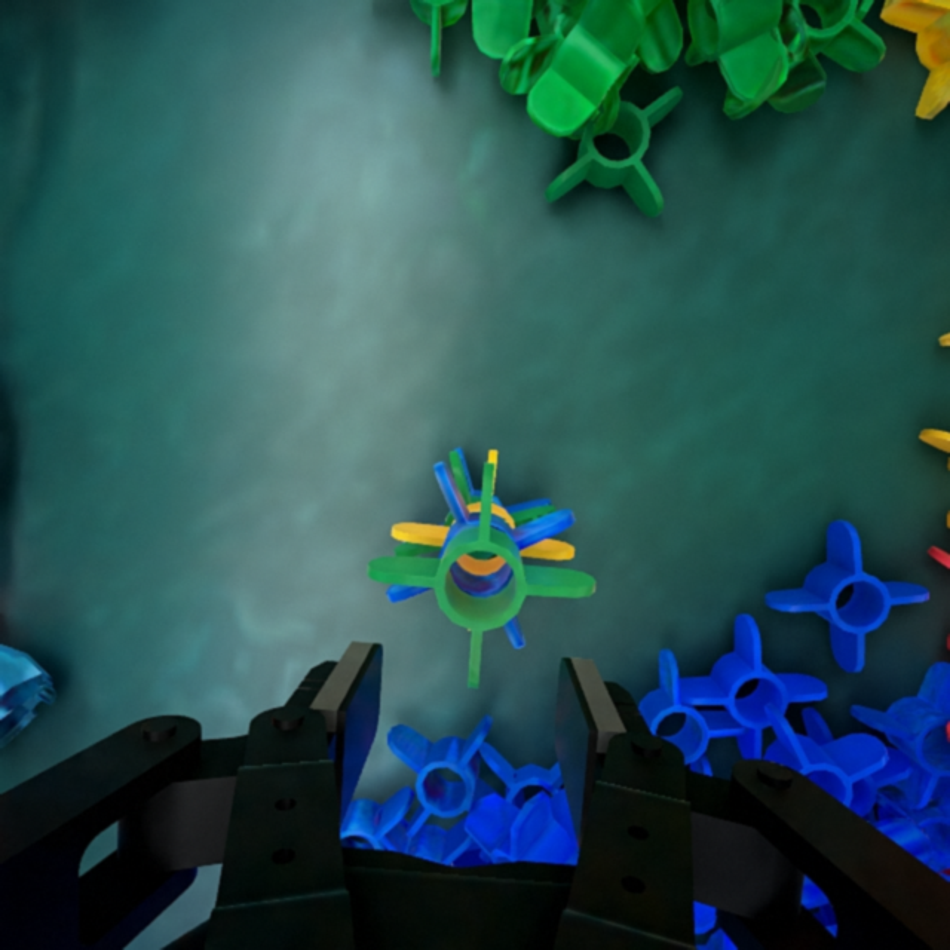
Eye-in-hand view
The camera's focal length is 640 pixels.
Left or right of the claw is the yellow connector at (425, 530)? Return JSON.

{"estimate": "left"}

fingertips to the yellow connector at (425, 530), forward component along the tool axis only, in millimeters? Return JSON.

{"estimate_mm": 56}

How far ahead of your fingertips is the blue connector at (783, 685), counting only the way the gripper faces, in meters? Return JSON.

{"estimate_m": 0.086}

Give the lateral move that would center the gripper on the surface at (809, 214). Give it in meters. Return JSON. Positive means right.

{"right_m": 0.122}

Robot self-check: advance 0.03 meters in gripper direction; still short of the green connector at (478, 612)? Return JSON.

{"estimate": false}

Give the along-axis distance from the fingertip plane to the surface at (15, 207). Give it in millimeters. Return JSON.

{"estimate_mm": 107}

